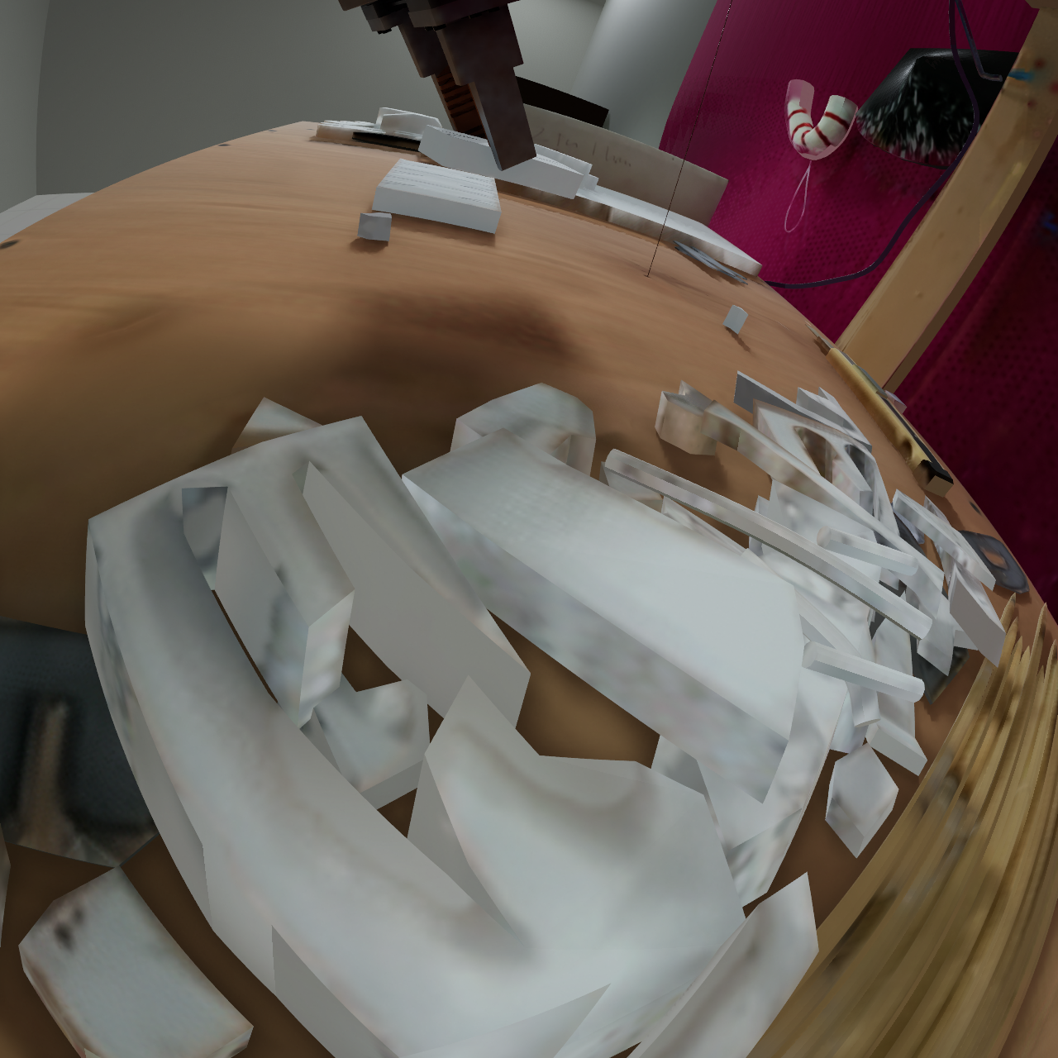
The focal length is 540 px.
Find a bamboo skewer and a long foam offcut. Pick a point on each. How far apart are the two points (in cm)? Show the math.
Bamboo skewer: pixel (905, 972), depth ≈ 4.8 cm
Long foam offcut: pixel (690, 621), depth ≈ 6.3 cm
Difference across the image ≈ 6.8 cm
Depth difference = 6.3 − 4.8 = 1.5 cm
Straight-line distance = √(difference across the image² + depth difference²) = √(6.8² + 1.5²) = 7.0 cm
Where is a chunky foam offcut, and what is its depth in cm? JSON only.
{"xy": [92, 947], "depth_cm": 3.0}
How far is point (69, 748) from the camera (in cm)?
4.6
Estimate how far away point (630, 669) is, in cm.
6.3
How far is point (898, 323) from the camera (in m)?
0.29
